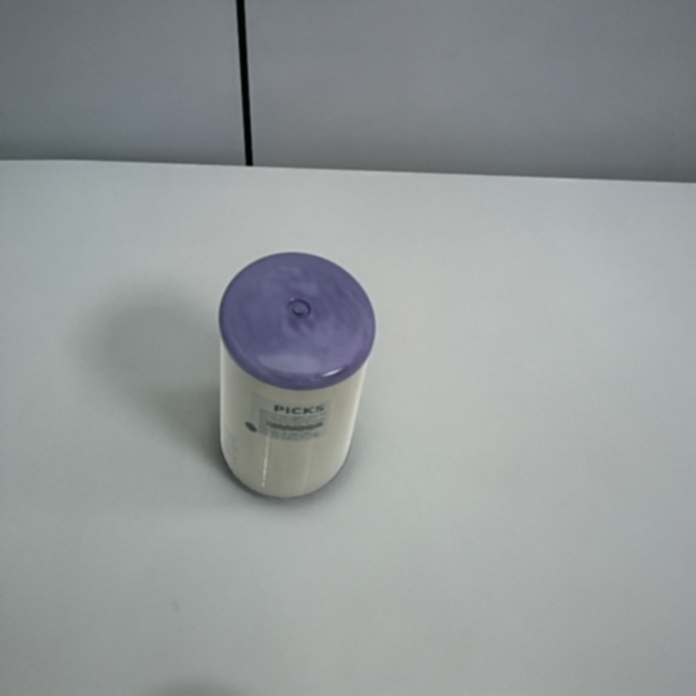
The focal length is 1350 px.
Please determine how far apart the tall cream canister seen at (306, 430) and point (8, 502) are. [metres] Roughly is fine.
0.16
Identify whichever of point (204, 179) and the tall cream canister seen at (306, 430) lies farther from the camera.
point (204, 179)
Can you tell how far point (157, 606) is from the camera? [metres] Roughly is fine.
0.61
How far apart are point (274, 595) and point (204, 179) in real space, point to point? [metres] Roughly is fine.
0.24
